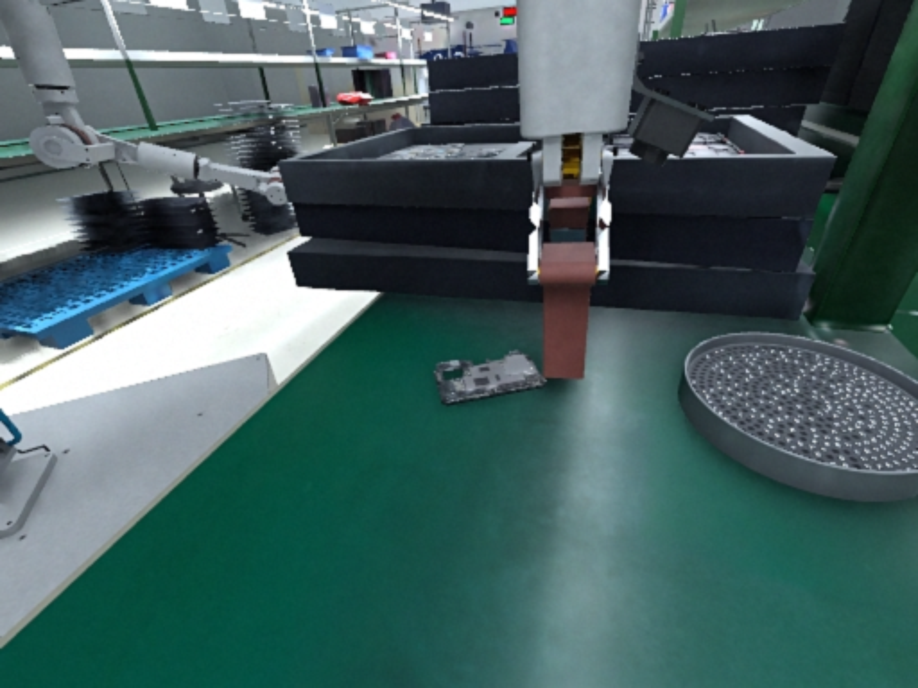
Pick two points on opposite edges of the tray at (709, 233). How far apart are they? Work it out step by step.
Actual size: about 3.6 cm
Edge pixels: (708, 264), (711, 215)
Size in the image = sqrt((711 - 708)^2 + (264 - 215)^2) = 49 px
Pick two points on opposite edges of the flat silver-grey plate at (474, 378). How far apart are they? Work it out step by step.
Actual size: about 6.6 cm
Edge pixels: (437, 385), (535, 367)
Size in the image = sqrt((535 - 437)^2 + (385 - 367)^2) = 100 px
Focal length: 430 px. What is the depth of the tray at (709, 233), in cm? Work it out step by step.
Depth = focal length * actual size / size in the image = 430 * 3.6 / 49 = 31.6 cm
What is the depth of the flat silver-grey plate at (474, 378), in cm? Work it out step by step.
Depth = focal length * actual size / size in the image = 430 * 6.6 / 100 = 28.4 cm
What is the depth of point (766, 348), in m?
0.272
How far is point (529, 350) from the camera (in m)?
0.309
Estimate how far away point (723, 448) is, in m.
0.214
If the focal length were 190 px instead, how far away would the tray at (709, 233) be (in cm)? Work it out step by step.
Depth = focal length * actual size / size in the image = 190 * 3.6 / 49 = 14.0 cm
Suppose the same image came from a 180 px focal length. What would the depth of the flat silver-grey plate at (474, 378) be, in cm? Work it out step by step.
Depth = focal length * actual size / size in the image = 180 * 6.6 / 100 = 11.9 cm
